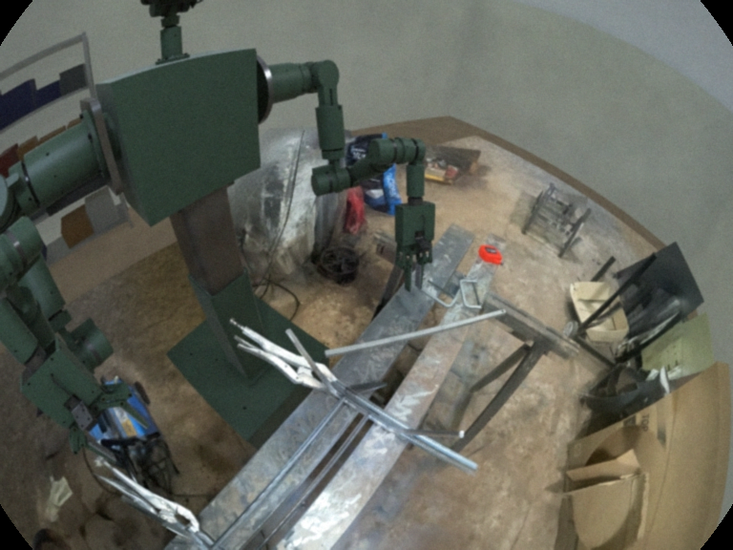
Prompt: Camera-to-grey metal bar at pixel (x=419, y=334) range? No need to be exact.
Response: About 0.69 metres from the camera.

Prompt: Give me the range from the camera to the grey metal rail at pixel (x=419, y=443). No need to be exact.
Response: That's 0.51 metres.

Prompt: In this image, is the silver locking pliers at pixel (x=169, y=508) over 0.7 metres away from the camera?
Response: nope

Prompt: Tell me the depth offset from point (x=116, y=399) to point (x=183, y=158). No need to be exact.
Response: I'd say 0.16 metres.

